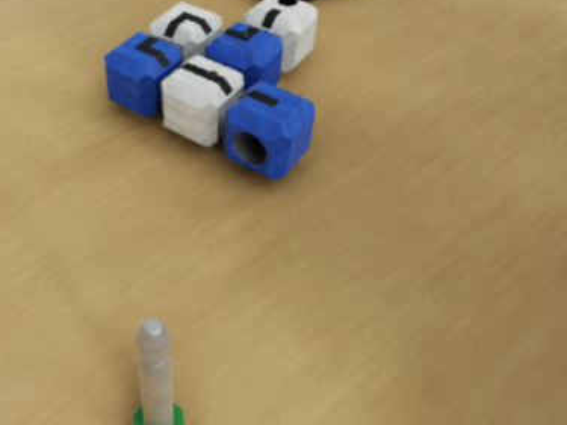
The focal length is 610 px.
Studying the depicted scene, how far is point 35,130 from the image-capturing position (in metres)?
0.251

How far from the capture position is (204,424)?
7.20 inches

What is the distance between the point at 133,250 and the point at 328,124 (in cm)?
10.7

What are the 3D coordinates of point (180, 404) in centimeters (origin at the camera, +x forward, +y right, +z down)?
(18.5, -3.2, 5.6)

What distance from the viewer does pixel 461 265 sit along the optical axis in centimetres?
23.4

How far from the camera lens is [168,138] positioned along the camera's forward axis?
0.258 meters

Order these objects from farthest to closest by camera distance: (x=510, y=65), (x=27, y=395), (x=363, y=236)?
(x=510, y=65)
(x=363, y=236)
(x=27, y=395)

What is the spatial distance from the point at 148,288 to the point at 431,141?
13.7 centimetres

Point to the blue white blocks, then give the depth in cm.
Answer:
[229,80], 24.4 cm

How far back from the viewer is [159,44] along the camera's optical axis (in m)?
0.254

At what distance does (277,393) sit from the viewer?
193 millimetres

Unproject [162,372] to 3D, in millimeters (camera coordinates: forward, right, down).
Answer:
(144, -29, 37)

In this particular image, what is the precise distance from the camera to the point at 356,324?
212mm

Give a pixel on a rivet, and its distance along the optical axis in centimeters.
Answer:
[159, 407], 15.6 centimeters

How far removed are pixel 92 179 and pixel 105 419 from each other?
97 millimetres

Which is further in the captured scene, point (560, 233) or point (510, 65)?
point (510, 65)

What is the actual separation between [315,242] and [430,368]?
0.175 ft

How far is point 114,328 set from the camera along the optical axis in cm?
19.7

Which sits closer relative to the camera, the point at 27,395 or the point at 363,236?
the point at 27,395
